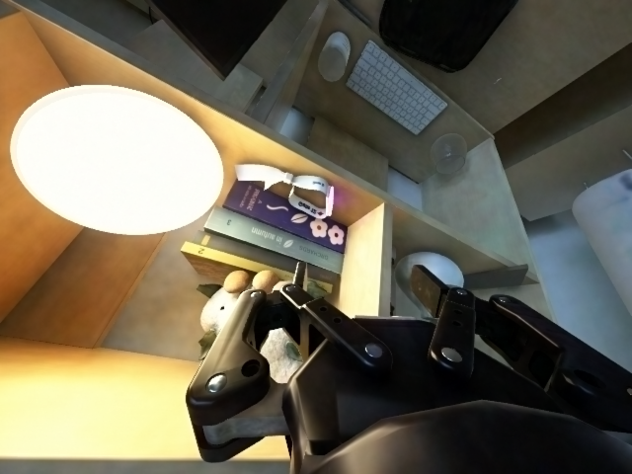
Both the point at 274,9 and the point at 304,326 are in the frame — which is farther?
the point at 274,9

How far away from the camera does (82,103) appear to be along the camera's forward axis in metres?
0.140

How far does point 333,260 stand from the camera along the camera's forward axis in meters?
0.304

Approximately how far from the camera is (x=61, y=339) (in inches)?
9.74

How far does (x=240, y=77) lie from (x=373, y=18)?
0.365 m

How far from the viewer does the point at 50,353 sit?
210 millimetres

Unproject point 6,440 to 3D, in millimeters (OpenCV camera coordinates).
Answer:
(-146, 96, 91)

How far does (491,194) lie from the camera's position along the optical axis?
21.08 inches

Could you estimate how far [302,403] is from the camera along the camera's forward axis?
5.6 cm

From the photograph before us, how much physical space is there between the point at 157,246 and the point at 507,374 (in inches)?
16.73

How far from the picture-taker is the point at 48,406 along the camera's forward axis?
0.400 ft

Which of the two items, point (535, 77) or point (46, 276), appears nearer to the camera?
point (46, 276)

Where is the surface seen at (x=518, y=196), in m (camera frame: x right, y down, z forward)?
(0.872, -0.176, 0.827)

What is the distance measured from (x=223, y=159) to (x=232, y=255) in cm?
12.9

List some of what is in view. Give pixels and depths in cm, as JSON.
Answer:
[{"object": "white glowing lamp", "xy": [87, 132], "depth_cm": 15.0}, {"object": "purple book", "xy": [254, 200], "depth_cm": 27.6}, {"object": "notebook", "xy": [489, 278], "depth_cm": 40.2}, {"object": "grey book", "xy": [221, 221], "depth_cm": 25.4}, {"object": "white keyboard", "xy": [382, 72], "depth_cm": 50.8}]

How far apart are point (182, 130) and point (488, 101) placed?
75.9cm

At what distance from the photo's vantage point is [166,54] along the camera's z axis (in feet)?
1.520

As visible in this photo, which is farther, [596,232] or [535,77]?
[596,232]
